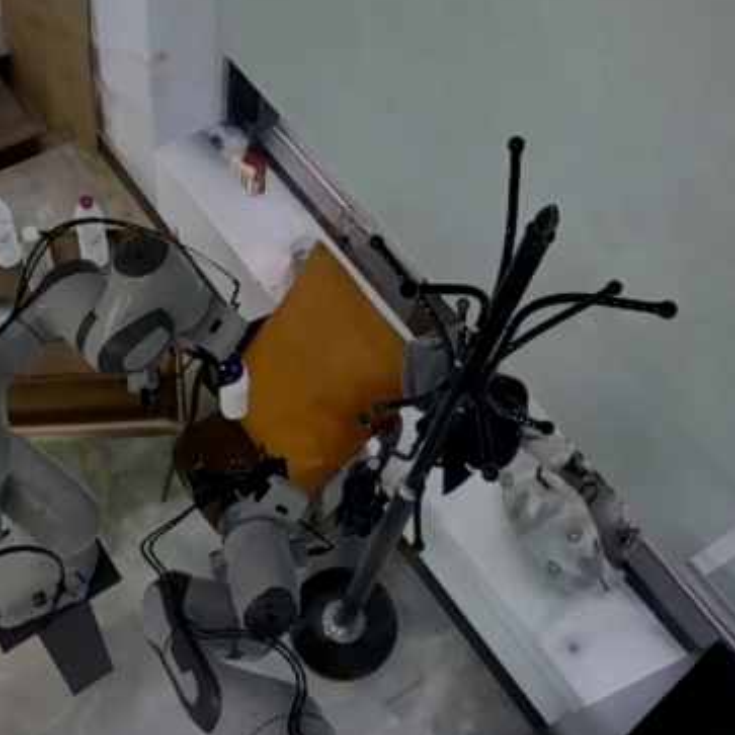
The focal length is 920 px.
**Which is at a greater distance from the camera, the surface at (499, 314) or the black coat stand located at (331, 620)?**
The black coat stand located at (331, 620).

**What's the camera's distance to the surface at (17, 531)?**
1.47 m.

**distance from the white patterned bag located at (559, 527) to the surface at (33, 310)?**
1.38 m.

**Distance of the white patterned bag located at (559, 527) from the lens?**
2.13 m.

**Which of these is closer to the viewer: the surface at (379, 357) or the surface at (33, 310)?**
The surface at (33, 310).

